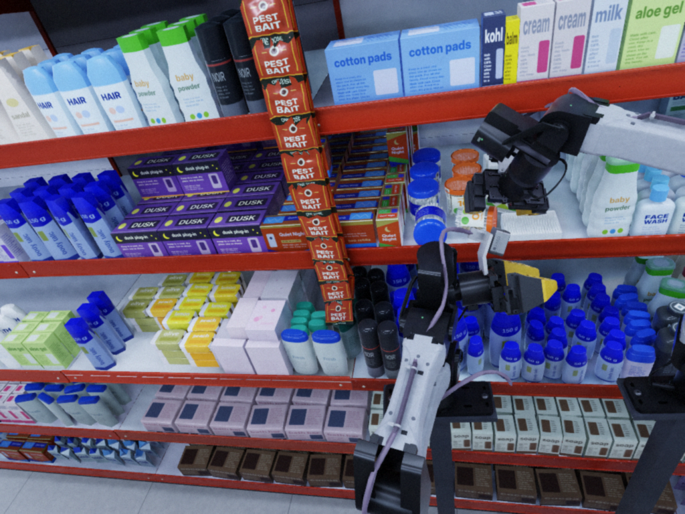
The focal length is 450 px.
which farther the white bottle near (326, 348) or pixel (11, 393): pixel (11, 393)
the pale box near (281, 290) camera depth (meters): 1.19
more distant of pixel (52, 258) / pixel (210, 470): pixel (210, 470)
